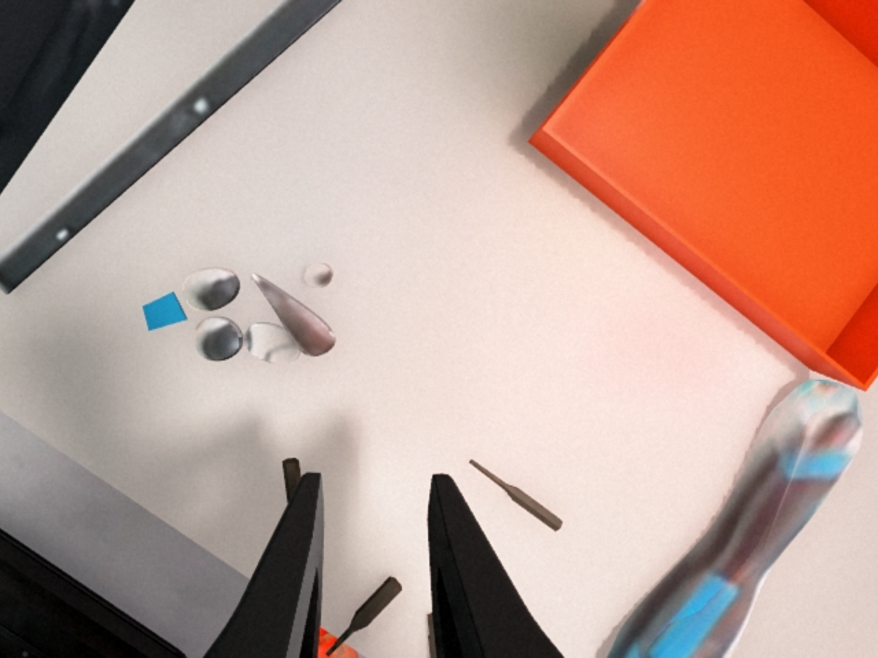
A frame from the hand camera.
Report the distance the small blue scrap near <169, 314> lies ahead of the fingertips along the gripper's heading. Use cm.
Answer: 5.3 cm.
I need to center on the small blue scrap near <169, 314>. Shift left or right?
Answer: Left.
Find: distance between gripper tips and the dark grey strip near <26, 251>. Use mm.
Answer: 107 mm.
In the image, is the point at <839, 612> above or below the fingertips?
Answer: Below.
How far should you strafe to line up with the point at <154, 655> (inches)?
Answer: Left by 3.4 in.
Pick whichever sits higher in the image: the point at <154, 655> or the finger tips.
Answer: The finger tips.
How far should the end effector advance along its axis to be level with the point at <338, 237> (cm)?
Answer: 6.6 cm.
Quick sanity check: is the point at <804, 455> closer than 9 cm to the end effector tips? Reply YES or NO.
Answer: NO.
